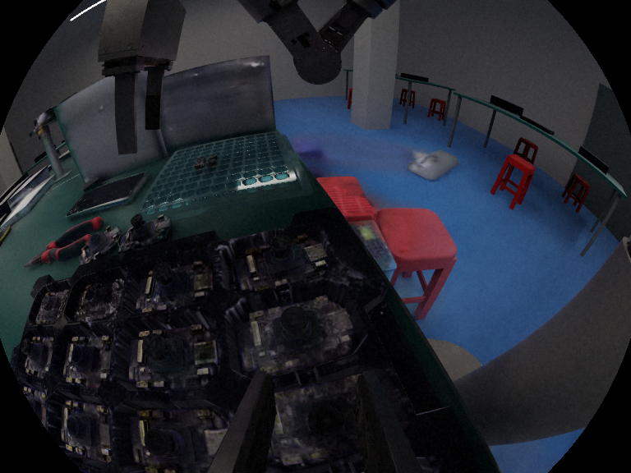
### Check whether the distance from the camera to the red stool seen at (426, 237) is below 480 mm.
no

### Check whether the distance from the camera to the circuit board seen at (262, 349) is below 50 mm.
no

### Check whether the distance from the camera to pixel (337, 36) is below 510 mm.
yes

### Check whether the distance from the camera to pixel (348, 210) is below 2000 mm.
yes

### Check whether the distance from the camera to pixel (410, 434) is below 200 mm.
yes

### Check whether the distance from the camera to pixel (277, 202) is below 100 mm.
no

